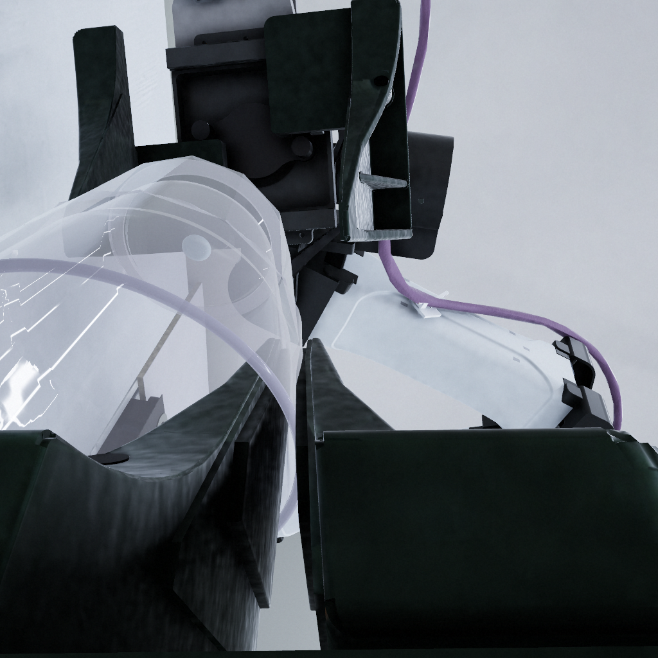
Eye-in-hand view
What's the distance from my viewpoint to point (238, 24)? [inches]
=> ~11.6 inches
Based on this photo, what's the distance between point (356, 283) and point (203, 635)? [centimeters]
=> ~33.1 centimeters
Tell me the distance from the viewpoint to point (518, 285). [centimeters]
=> ~81.4 centimeters
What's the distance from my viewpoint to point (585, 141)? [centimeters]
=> ~70.0 centimeters
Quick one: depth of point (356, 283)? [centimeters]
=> ~39.9 centimeters
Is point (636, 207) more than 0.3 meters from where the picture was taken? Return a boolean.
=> true
